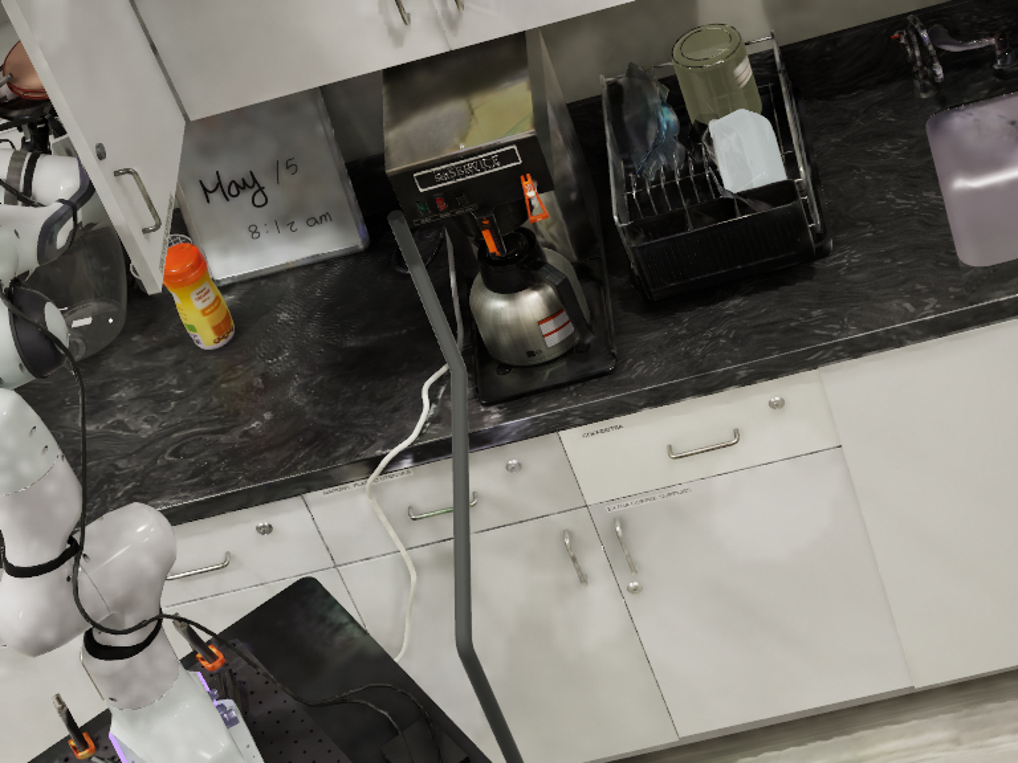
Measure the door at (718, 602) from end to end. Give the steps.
Real size ≈ 39.0 cm
Endpoints: (633, 623), (877, 565)
Size in the image = √((877 - 633)² + (623 - 565)²) = 251 px
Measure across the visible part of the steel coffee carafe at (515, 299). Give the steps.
Real size ≈ 16.2 cm
Endpoints: (473, 315), (576, 277)
Size in the image = √((576 - 473)² + (315 - 277)²) = 110 px
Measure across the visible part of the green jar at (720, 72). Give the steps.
Real size ≈ 11.0 cm
Endpoints: (680, 84), (750, 64)
Size in the image = √((750 - 680)² + (84 - 64)²) = 73 px
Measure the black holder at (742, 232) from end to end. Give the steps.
Real size ≈ 25.5 cm
Endpoints: (635, 263), (805, 217)
Size in the image = √((805 - 635)² + (263 - 217)²) = 176 px
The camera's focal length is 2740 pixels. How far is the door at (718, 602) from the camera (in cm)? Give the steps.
Distance = focal length · real size / size in the image = 2740 · 39.0 / 251 = 425.7 cm
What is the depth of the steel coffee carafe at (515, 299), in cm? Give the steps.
Distance = focal length · real size / size in the image = 2740 · 16.2 / 110 = 403.5 cm
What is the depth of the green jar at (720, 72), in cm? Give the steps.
Distance = focal length · real size / size in the image = 2740 · 11.0 / 73 = 412.9 cm
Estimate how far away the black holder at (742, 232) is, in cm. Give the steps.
Distance = focal length · real size / size in the image = 2740 · 25.5 / 176 = 397.0 cm
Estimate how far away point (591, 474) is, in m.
4.091
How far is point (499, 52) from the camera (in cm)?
391.4
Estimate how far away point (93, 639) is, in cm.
355.1
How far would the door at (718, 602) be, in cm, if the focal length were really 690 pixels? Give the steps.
Distance = focal length · real size / size in the image = 690 · 39.0 / 251 = 107.2 cm
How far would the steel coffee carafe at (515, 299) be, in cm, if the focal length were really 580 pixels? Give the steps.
Distance = focal length · real size / size in the image = 580 · 16.2 / 110 = 85.4 cm
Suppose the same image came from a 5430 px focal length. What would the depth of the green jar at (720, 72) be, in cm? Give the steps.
Distance = focal length · real size / size in the image = 5430 · 11.0 / 73 = 818.2 cm
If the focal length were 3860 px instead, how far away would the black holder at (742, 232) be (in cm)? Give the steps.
Distance = focal length · real size / size in the image = 3860 · 25.5 / 176 = 559.3 cm
